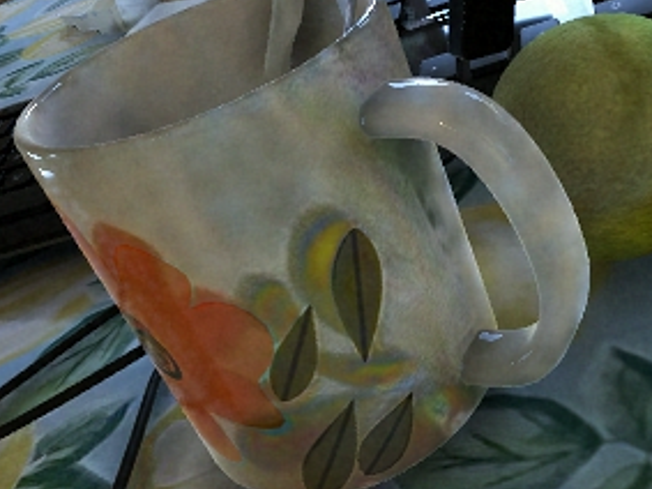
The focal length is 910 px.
### How far does the camera sit from the white mug at (337, 372) (m)? Digits only.
0.193

### Would the spot at pixel (137, 98) be farther from the viewpoint than the crumpled white tissue at (97, 17)? Return a boolean.
false

### Is it the case that the spot at pixel (77, 358) lies farther from the camera than the spot at pixel (383, 430)? Return a boolean.
true

### For this image, determine the depth of the spot at pixel (630, 79). Answer in m. Digits only.
0.205

### What distance separates the spot at pixel (130, 425) from the camera (m)? Digits only.
0.272

### Need depth of the spot at pixel (289, 460) from the camera. Answer in m. Digits only.
0.207

### Can you tell how far the spot at pixel (143, 171) is from the camera (m)? Digits only.
0.168

